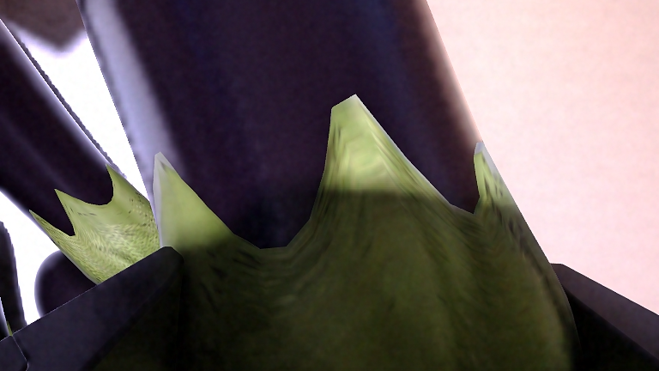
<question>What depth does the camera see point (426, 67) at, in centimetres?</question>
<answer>It's about 11.8 centimetres away.</answer>
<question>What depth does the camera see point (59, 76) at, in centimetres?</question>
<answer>It's about 45.2 centimetres away.</answer>
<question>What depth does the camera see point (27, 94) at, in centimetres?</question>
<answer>It's about 38.3 centimetres away.</answer>
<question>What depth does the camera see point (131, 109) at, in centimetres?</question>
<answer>It's about 13.2 centimetres away.</answer>
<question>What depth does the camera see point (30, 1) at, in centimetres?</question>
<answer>It's about 45.8 centimetres away.</answer>
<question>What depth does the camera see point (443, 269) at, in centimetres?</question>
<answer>It's about 8.3 centimetres away.</answer>
